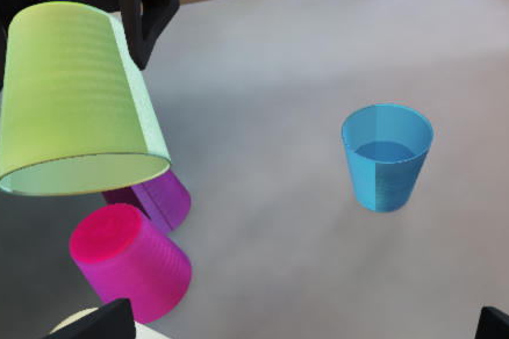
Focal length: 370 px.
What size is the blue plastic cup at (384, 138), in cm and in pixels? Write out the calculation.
Real span ≈ 9.6 cm
Opposite edges: (359, 202), (399, 104)
Span in pixels = √((399 - 359)² + (202 - 104)²) = 106 px
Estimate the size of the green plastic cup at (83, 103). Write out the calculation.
Real span ≈ 10.2 cm
Opposite edges: (83, 3), (83, 193)
Span in pixels = 193 - 3 = 190 px
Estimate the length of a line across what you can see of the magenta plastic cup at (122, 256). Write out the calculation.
Real span ≈ 10.1 cm
Opposite edges: (83, 219), (174, 306)
Span in pixels = √((174 - 83)² + (306 - 219)²) = 126 px
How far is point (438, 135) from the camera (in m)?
0.419
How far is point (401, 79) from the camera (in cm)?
50.2
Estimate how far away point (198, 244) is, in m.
0.352
